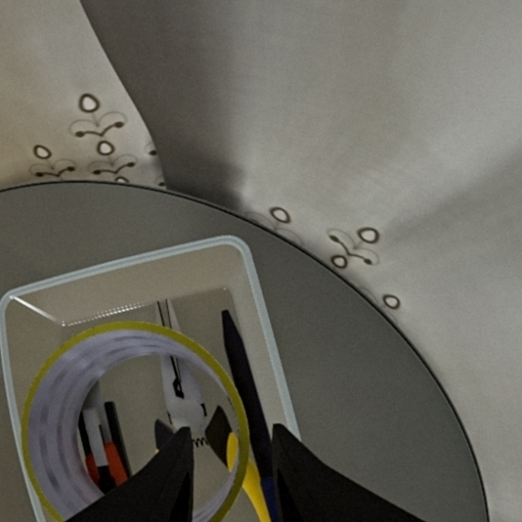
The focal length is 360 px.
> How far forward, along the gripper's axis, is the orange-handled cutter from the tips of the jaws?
0.029 m.
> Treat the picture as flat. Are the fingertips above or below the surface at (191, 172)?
Below.
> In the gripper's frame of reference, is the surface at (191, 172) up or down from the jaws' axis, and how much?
Up 0.082 m.
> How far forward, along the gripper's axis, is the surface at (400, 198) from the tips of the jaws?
0.037 m.
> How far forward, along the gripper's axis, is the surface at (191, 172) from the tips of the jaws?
0.114 m.
